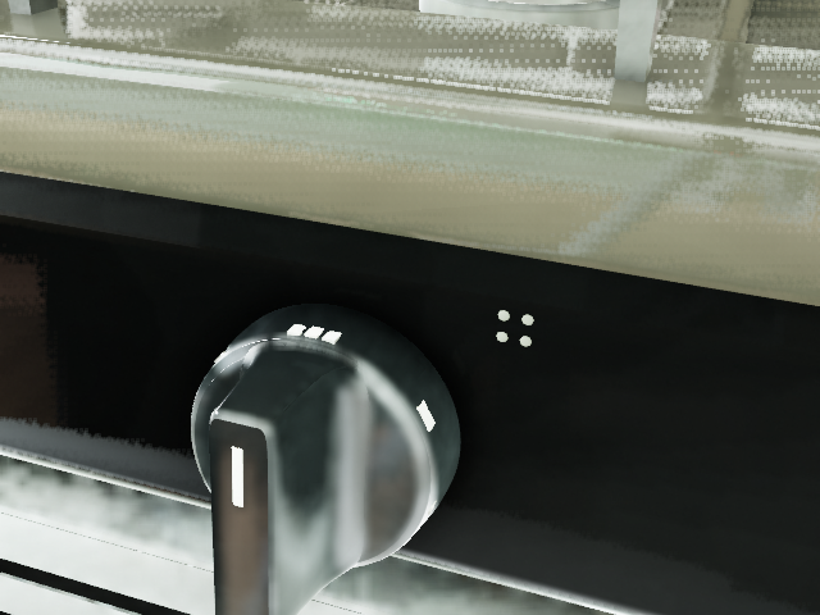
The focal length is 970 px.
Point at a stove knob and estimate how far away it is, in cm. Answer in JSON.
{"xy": [319, 481], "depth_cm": 17.3}
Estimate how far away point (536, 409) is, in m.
0.18
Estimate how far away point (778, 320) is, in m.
0.16
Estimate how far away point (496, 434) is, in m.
0.19
